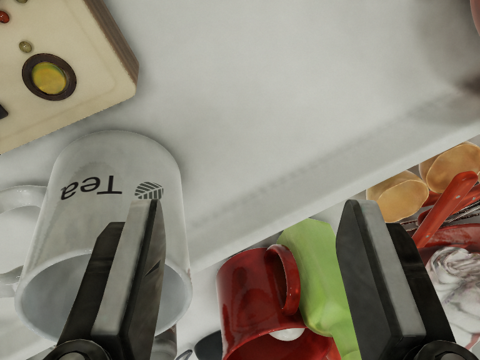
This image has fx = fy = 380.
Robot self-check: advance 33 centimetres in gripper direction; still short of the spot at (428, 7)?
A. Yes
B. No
B
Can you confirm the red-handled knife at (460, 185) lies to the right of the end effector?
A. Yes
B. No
A
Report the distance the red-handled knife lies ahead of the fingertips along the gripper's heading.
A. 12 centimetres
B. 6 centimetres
A
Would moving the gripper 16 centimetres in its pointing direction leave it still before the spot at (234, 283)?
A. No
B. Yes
A
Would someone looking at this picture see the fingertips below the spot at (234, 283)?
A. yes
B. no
B
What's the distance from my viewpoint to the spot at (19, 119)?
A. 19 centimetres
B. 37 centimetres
A
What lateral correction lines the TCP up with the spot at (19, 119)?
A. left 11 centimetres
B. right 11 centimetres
A
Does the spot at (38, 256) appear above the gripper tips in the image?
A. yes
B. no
B
